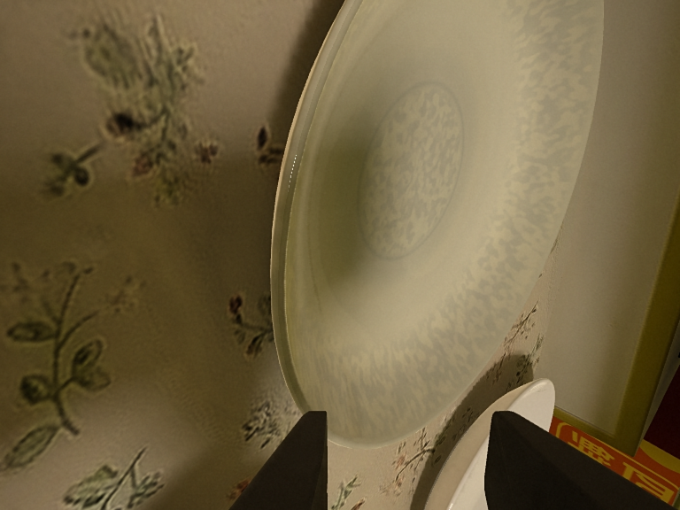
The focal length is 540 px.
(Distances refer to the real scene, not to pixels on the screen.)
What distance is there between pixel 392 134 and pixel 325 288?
0.050 meters

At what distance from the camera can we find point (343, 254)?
16.4 cm

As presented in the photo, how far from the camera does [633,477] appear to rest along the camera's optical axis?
61.3 centimetres

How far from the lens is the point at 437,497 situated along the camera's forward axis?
28.8 cm

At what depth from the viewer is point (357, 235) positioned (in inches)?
6.54

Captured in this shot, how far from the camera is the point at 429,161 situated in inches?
7.23

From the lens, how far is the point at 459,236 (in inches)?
8.59

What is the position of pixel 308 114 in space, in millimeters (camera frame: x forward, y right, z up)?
(98, -6, 25)

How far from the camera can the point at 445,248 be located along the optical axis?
214mm

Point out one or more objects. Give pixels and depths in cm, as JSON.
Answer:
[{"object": "speckled plate", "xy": [420, 168], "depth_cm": 18.1}]

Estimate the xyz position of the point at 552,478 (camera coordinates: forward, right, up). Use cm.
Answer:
(5.5, 2.2, -2.3)

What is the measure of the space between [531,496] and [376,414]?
11.6cm

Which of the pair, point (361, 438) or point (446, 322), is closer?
point (361, 438)

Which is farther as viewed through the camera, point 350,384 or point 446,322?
point 446,322

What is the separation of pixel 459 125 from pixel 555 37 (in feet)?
0.153

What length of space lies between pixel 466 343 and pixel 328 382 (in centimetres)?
8.3

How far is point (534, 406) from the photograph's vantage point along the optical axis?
1.236 feet

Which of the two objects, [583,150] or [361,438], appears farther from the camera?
[583,150]
